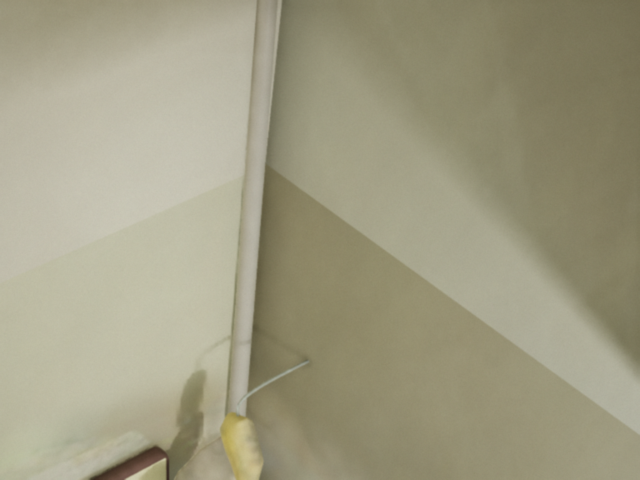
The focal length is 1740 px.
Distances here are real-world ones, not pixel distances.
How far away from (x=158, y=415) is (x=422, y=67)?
1.976ft

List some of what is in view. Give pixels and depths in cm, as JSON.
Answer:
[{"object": "yellow cylinder", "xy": [246, 437], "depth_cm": 197.6}]

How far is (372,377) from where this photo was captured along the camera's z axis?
1.96 metres

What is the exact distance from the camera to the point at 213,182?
6.272 ft

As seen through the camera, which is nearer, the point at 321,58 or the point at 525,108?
the point at 525,108

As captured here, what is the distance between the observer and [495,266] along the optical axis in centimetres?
173.0

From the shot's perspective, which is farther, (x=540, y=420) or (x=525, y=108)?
(x=540, y=420)

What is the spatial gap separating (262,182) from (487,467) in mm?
400

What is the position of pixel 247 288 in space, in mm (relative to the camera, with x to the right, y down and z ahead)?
(-85, 57, 2025)

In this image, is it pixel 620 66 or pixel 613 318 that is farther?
pixel 613 318

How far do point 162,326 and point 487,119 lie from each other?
1.688 ft

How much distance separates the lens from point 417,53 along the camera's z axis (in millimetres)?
1702

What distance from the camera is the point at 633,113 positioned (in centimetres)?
151.8

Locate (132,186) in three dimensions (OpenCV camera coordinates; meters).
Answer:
(-0.195, -0.056, 1.820)

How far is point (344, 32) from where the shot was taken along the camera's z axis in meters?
1.77

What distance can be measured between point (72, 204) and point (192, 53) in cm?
19.5

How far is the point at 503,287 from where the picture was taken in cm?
173.2

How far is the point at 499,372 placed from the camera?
1.78m
